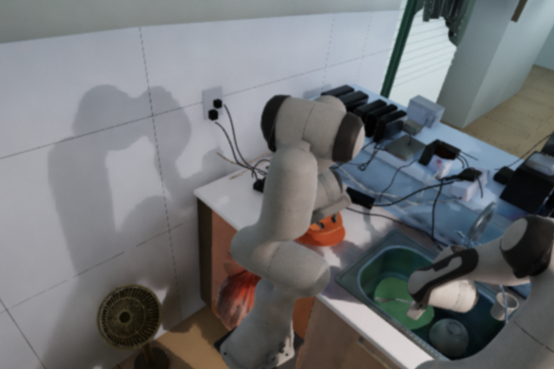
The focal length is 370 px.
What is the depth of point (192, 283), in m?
1.971
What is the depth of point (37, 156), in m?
1.084
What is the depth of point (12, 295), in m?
1.258
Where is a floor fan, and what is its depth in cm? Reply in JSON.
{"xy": [130, 313], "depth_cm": 146.0}
